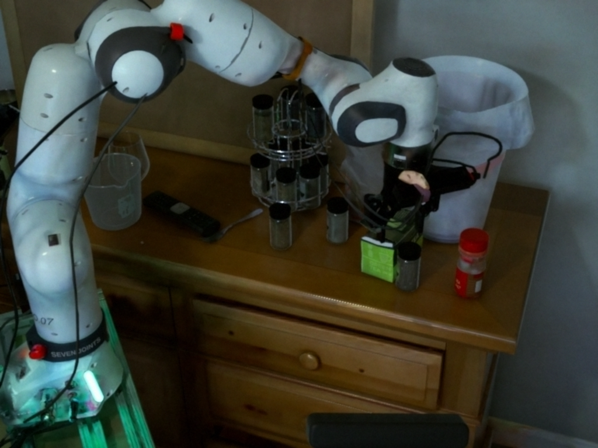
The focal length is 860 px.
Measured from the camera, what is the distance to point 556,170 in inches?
75.34

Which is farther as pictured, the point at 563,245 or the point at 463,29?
the point at 563,245

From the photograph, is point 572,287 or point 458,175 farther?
point 572,287

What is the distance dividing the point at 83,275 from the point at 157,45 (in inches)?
14.39

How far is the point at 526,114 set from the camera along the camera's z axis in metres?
1.58

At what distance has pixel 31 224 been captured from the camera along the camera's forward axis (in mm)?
1268

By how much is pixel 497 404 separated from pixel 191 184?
3.555ft

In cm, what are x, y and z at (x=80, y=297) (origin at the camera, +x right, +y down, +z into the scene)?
(-34.9, 11.8, 136.9)

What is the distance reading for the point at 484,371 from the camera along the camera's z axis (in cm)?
167.2

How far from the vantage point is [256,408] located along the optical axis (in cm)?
197.1

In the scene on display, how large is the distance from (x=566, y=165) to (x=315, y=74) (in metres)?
0.75

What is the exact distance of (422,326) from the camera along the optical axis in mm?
1586

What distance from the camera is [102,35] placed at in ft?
3.79

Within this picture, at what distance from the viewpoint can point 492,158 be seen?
4.940ft

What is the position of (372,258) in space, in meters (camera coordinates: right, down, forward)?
(0.142, 0.066, 1.650)

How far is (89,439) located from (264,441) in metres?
0.91

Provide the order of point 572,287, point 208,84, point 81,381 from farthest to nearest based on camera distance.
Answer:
point 572,287, point 208,84, point 81,381
